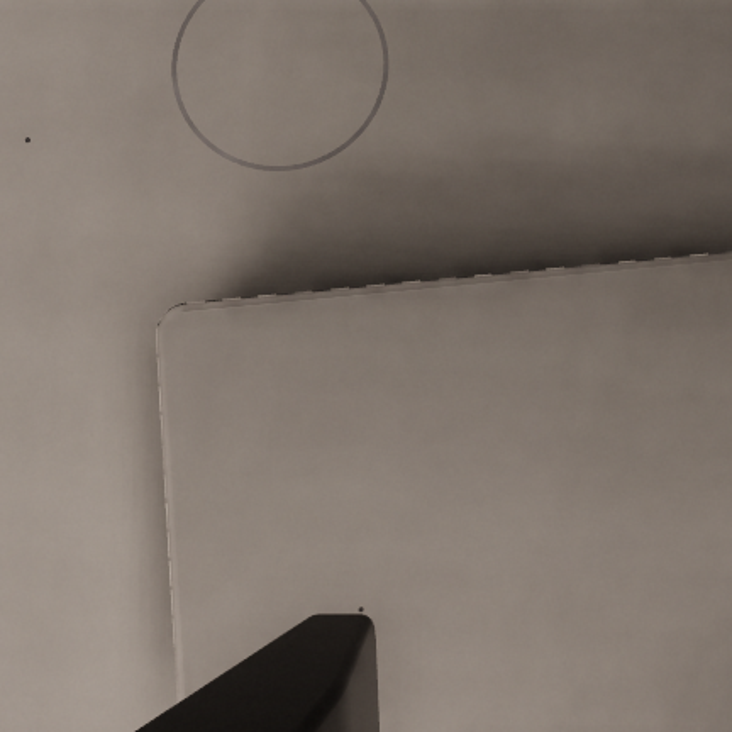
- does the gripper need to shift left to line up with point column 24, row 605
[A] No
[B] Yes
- [B] Yes
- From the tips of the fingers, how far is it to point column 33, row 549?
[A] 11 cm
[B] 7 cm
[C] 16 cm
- [B] 7 cm
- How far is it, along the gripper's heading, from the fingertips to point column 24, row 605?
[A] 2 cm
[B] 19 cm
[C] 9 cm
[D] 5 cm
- [D] 5 cm
